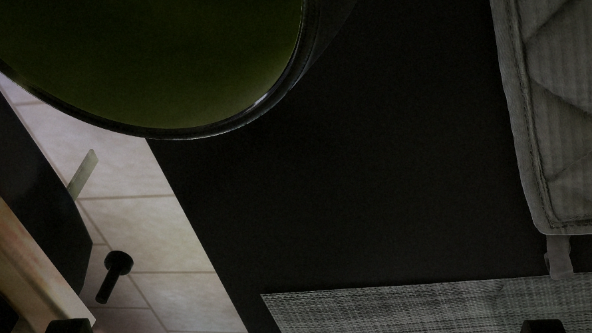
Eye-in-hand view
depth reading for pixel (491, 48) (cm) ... 24.3
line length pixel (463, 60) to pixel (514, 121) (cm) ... 3.4
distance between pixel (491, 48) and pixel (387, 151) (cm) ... 7.1
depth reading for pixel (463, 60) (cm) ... 24.9
